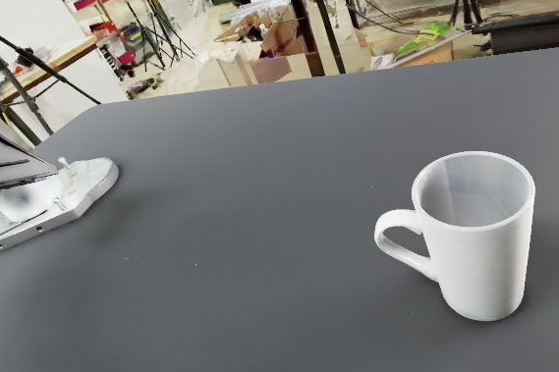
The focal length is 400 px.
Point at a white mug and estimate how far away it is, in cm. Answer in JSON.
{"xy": [455, 213], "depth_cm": 35.5}
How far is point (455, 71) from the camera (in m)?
0.684
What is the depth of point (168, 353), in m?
0.402
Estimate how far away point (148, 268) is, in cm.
51.2
